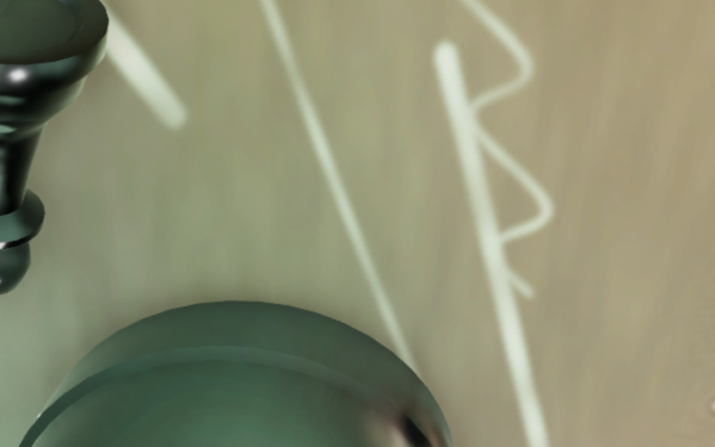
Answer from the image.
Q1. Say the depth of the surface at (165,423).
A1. Around 4.6 inches

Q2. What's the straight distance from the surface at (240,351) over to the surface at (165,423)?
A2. Around 0.6 inches

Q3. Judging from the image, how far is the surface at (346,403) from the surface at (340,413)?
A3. Around 0.1 inches

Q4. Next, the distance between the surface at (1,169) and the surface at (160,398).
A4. Around 1.3 inches

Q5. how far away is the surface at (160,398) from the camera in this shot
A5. Around 4.8 inches

